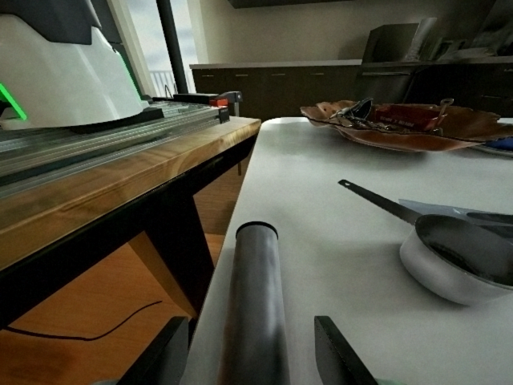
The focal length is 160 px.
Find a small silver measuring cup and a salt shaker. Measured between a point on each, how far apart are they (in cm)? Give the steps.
Small silver measuring cup: at (476, 251), depth: about 11.9 cm
Salt shaker: at (253, 345), depth: about 6.8 cm
Gap in the image plane: about 16.2 cm
Depth gap = 11.9 - 6.8 = 5.1 cm
Straight-line distance = sqrt(gap in the image plane^2 + depth gap^2) = sqrt(16.2^2 + 5.1^2) = 17.0 cm
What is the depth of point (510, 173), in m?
0.230
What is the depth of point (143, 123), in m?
0.286
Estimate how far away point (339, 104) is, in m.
0.424
